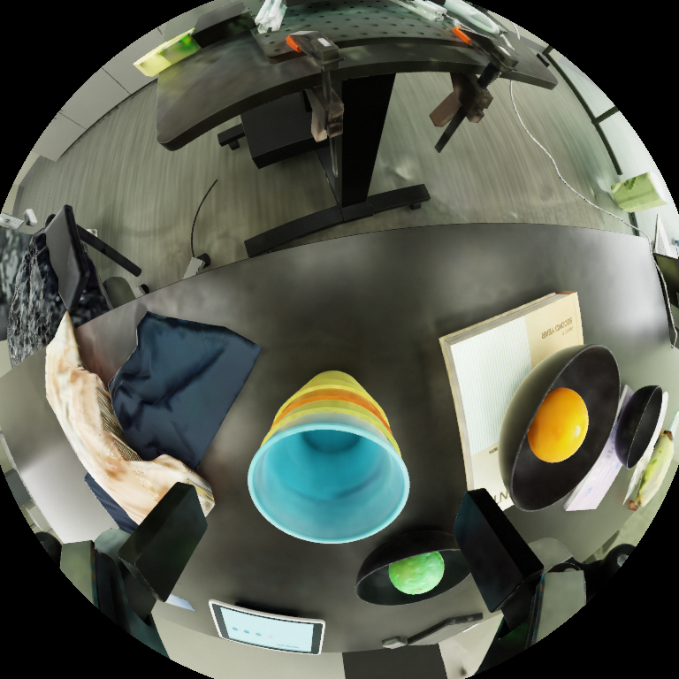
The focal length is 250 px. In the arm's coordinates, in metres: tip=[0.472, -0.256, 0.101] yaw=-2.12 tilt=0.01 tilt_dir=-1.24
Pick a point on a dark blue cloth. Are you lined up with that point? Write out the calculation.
Dark blue cloth: pixel (171, 353)
Spot straight below the gripper: (333, 398)
Gap right in the image ≈ -0.179 m
Gap up in the image ≈ 0.021 m
Image right, in the arm's axes = (cos(yaw), sin(yaw)) = (cos(-2.12), sin(-2.12)) = (-0.522, -0.853)
Image up, in the arm's axes = (-sin(yaw), cos(yaw)) = (0.853, -0.522)
Move = gap right × image right + gap up × image up = -0.179 × (-0.522, -0.853) + 0.021 × (0.853, -0.522) = (0.111, 0.142) m
Goal = tip + move = (0.472, -0.256) + (0.111, 0.142) = (0.583, -0.114) m
Length of the move = √(0.111² + 0.142²) = 0.180 m
Lined up (within 0.02 m)? 0.180 ≥ 0.02, so no
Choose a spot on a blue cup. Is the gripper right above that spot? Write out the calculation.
Blue cup: pixel (338, 453)
Spot straight below the gripper: (333, 398)
Gap right in the image ≈ 0.003 m
Gap up in the image ≈ -0.046 m
Image right, in the arm's axes = (cos(yaw), sin(yaw)) = (cos(-2.12), sin(-2.12)) = (-0.522, -0.853)
Image up, in the arm's axes = (-sin(yaw), cos(yaw)) = (0.853, -0.522)
Move = gap right × image right + gap up × image up = 0.003 × (-0.522, -0.853) + (-0.046) × (0.853, -0.522) = (-0.041, 0.021) m
Goal = tip + move = (0.472, -0.256) + (-0.041, 0.021) = (0.431, -0.235) m
Length of the move = √((-0.041)² + 0.021²) = 0.046 m
Lined up (within 0.02 m)? 0.046 ≥ 0.02, so no
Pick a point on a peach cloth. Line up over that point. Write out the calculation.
Peach cloth: pixel (134, 485)
Spot straight below the gripper: (333, 398)
Gap right in the image ≈ -0.227 m
Gap up in the image ≈ -0.122 m
Image right, in the arm's axes = (cos(yaw), sin(yaw)) = (cos(-2.12), sin(-2.12)) = (-0.522, -0.853)
Image up, in the arm's axes = (-sin(yaw), cos(yaw)) = (0.853, -0.522)
Move = gap right × image right + gap up × image up = -0.227 × (-0.522, -0.853) + (-0.122) × (0.853, -0.522) = (0.014, 0.257) m
Goal = tip + move = (0.472, -0.256) + (0.014, 0.257) = (0.486, 0.001) m
Length of the move = √(0.014² + 0.257²) = 0.257 m
Lined up before the move (within 0.02 m)? 0.257 ≥ 0.02, so no
